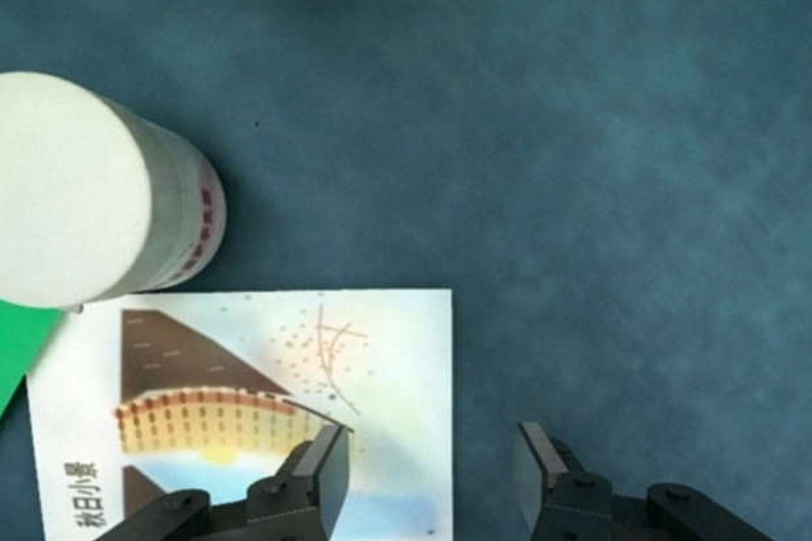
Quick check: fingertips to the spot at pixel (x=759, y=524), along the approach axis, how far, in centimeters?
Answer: about 2.0 cm
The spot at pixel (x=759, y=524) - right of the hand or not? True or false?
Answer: true
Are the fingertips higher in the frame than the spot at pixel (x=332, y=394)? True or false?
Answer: false
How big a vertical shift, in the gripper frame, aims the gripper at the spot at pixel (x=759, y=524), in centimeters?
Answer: down by 3.6 cm
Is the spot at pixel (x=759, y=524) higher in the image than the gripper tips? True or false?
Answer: false
